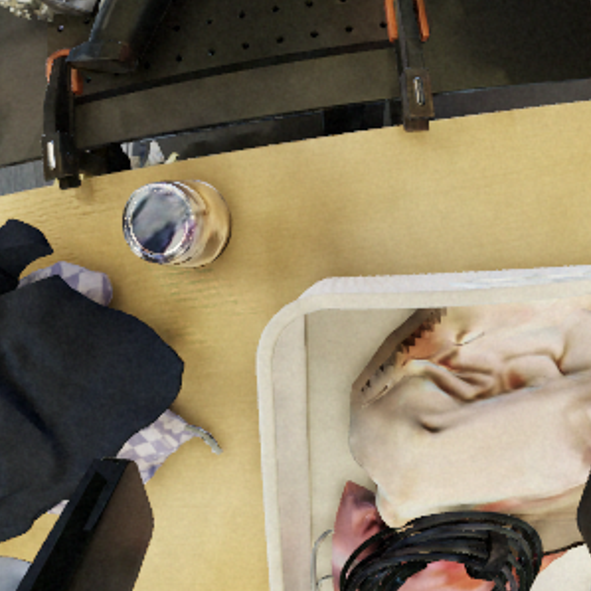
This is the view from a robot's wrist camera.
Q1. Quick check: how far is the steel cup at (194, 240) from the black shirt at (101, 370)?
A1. Around 4.3 inches

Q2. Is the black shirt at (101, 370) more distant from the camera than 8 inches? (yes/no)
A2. Yes

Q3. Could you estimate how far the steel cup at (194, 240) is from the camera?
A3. Around 11.3 inches

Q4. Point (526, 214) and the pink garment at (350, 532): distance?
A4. Around 10.7 inches

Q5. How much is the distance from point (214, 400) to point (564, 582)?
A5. Around 14.7 inches

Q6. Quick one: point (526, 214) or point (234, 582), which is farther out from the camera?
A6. Point (234, 582)

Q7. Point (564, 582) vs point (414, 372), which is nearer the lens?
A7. Point (414, 372)

